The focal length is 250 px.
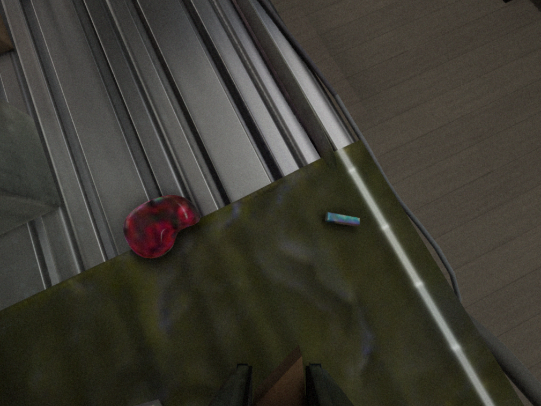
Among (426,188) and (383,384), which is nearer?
(383,384)

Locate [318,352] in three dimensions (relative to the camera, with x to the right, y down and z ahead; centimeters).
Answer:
(2.9, 8.9, 14.7)

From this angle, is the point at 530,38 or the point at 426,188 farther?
the point at 530,38

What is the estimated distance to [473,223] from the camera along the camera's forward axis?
89.8 centimetres

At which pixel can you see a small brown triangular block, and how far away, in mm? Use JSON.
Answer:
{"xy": [271, 391], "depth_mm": 94}

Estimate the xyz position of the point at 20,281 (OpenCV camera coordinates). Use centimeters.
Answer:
(-16.2, 5.1, 16.1)

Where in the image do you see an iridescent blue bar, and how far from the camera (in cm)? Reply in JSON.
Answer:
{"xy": [332, 217], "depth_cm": 15.5}

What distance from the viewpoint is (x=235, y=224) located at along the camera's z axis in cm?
16.4

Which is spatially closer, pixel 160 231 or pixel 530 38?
pixel 160 231

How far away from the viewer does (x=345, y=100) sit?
101.7 centimetres

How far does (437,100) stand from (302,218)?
1150 millimetres

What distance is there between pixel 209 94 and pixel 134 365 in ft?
0.610

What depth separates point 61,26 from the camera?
0.203 meters

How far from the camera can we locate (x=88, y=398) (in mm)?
145

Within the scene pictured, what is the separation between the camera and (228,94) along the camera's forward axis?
19.9 centimetres

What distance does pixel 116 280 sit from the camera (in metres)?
0.158

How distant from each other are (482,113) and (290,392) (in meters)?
1.299

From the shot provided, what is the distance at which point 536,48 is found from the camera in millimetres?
1046
